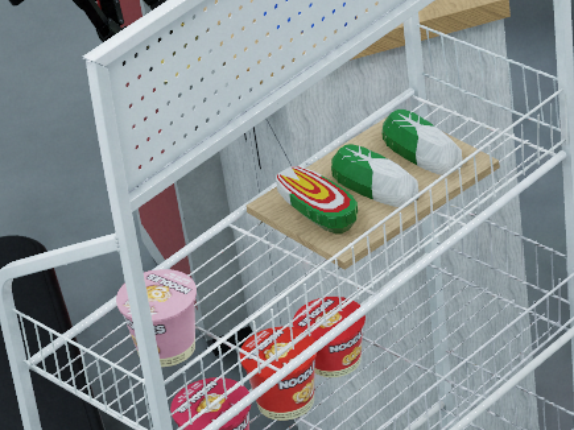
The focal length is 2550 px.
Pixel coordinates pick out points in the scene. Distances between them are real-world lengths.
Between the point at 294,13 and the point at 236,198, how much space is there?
129.2 centimetres

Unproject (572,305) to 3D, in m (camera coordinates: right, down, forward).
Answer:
(0.352, 0.112, 3.151)

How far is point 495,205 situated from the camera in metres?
2.935

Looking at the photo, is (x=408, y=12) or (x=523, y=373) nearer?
(x=408, y=12)

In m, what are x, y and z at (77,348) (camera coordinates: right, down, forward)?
(-0.305, 0.195, 3.709)

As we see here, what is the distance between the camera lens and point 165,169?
2.481 metres

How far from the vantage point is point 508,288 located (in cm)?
346.5

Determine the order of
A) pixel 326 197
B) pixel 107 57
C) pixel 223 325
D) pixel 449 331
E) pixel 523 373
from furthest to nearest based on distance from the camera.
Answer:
pixel 223 325
pixel 449 331
pixel 523 373
pixel 326 197
pixel 107 57

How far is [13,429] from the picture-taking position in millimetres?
3574

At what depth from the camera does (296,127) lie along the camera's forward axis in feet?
10.541

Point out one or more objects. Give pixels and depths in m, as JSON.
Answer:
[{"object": "white wire rack", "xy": [137, 36], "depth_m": 2.363}]

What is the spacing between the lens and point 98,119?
237.8cm

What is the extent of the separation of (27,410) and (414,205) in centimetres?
48.6

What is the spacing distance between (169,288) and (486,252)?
2.490ft

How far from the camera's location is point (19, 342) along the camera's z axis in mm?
2768

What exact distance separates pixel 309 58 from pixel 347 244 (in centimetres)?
36.2

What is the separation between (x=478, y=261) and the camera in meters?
3.263

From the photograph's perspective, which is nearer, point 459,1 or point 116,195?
point 116,195
